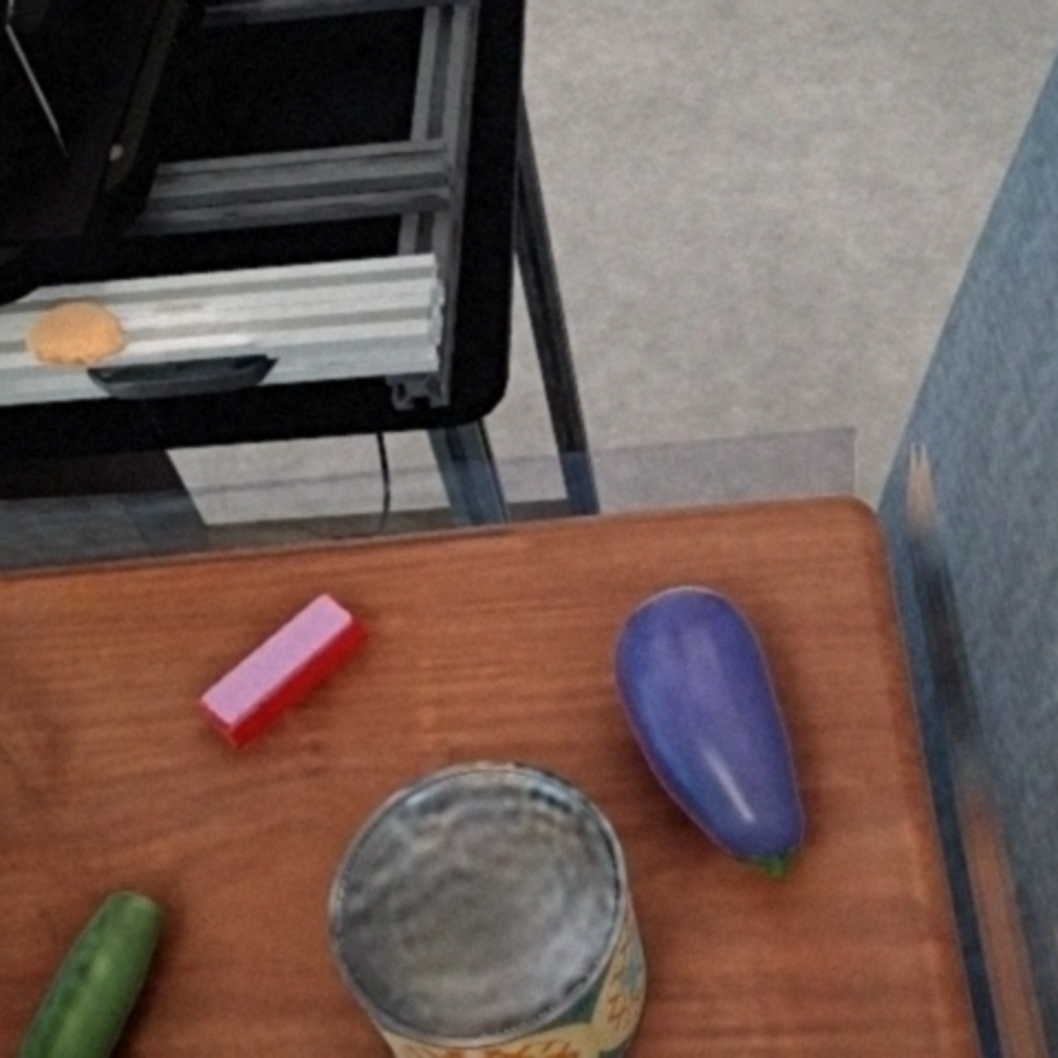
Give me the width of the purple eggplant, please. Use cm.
4
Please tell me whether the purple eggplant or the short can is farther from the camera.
purple eggplant
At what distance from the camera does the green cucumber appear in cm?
37
